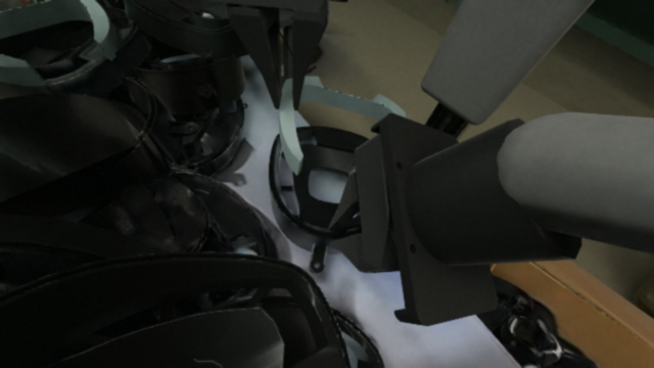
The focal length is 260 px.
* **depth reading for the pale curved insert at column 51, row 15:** 0.236 meters
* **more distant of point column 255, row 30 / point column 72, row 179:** Point column 72, row 179
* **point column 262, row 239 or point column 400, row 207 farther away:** Point column 262, row 239
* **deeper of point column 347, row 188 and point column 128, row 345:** Point column 347, row 188
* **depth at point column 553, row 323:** 0.711 meters
